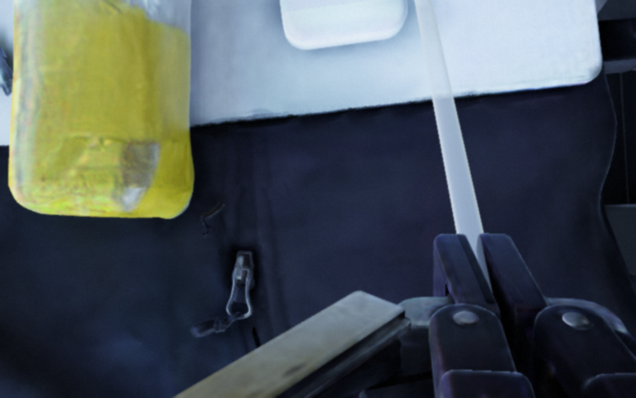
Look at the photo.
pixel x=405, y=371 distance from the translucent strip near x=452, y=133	3.5 inches
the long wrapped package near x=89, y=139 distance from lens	10.8 inches
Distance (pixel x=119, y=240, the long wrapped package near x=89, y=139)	3.0 inches
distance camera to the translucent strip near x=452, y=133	7.6 inches
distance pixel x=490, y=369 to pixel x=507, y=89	9.3 inches
